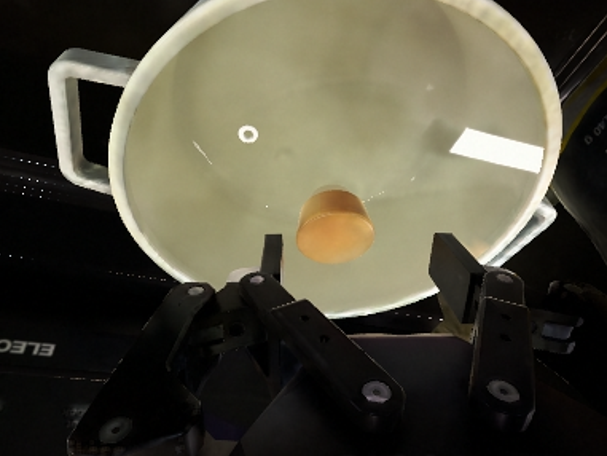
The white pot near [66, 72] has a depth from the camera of 16.8 centimetres.
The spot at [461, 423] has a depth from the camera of 7.4 centimetres.
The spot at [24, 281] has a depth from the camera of 31.4 centimetres.
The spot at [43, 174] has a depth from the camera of 33.6 centimetres.
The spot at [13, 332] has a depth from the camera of 24.7 centimetres.
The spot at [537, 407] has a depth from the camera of 7.8 centimetres.
